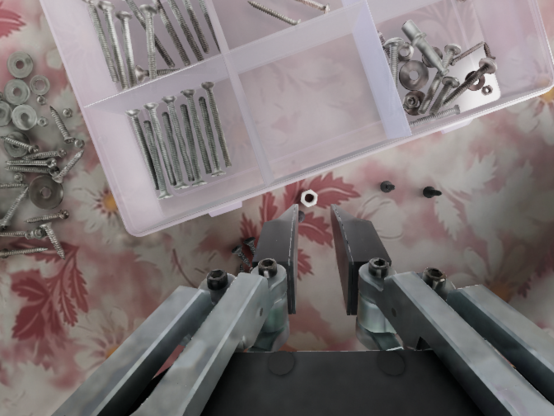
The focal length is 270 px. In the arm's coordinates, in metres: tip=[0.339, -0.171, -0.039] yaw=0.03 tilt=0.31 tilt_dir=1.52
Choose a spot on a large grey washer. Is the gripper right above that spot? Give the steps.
Large grey washer: at (48, 183)
Where the gripper would land: (311, 202)
Error right in the image ~ -0.175 m
Error up in the image ~ 0.016 m
Image right, in the arm's axes = (cos(yaw), sin(yaw)) = (cos(0.03), sin(0.03)) = (1.000, 0.030)
Image up, in the arm's axes = (-sin(yaw), cos(yaw)) = (-0.030, 1.000)
Move = error right * image right + error up * image up = -0.175 * (1.000, 0.030) + 0.016 * (-0.030, 1.000) = (-0.175, 0.011) m
Goal = tip + move = (0.339, -0.171) + (-0.175, 0.011) = (0.164, -0.160) m
Length of the move = sqrt((-0.175)**2 + 0.011**2) = 0.175 m
Lined up (within 0.02 m)? 0.175 >= 0.02, so no
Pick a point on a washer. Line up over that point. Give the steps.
Washer: at (33, 120)
Where the gripper would land: (311, 202)
Error right in the image ~ -0.182 m
Error up in the image ~ 0.057 m
Image right, in the arm's axes = (cos(yaw), sin(yaw)) = (cos(0.03), sin(0.03)) = (1.000, 0.030)
Image up, in the arm's axes = (-sin(yaw), cos(yaw)) = (-0.030, 1.000)
Move = error right * image right + error up * image up = -0.182 * (1.000, 0.030) + 0.057 * (-0.030, 1.000) = (-0.184, 0.052) m
Goal = tip + move = (0.339, -0.171) + (-0.184, 0.052) = (0.155, -0.119) m
Length of the move = sqrt((-0.184)**2 + 0.052**2) = 0.191 m
Lined up before the move (within 0.02 m)? 0.191 >= 0.02, so no
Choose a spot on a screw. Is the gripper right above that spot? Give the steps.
Screw: at (448, 85)
Where the gripper would land: (311, 202)
Error right in the image ~ 0.085 m
Error up in the image ~ 0.070 m
Image right, in the arm's axes = (cos(yaw), sin(yaw)) = (cos(0.03), sin(0.03)) = (1.000, 0.030)
Image up, in the arm's axes = (-sin(yaw), cos(yaw)) = (-0.030, 1.000)
Move = error right * image right + error up * image up = 0.085 * (1.000, 0.030) + 0.070 * (-0.030, 1.000) = (0.083, 0.073) m
Goal = tip + move = (0.339, -0.171) + (0.083, 0.073) = (0.422, -0.098) m
Length of the move = sqrt(0.083**2 + 0.073**2) = 0.111 m
Lined up (within 0.02 m)? 0.111 >= 0.02, so no
